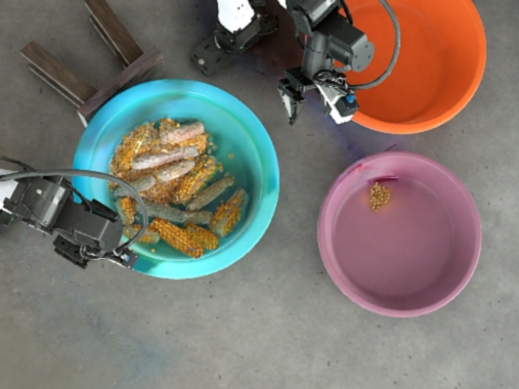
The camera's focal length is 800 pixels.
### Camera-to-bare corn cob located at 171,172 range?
1.73 meters

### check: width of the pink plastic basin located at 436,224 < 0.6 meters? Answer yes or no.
yes

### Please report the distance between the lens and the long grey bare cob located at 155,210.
1.72 meters

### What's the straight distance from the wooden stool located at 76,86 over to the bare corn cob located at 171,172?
0.26 meters

